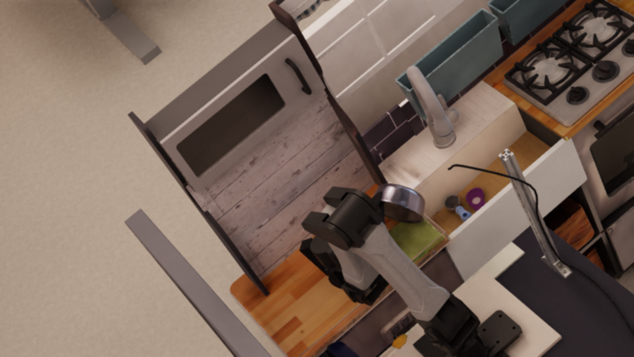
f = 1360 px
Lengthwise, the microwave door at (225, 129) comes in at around 0.3 m.
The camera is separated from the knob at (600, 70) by 2.8 m.
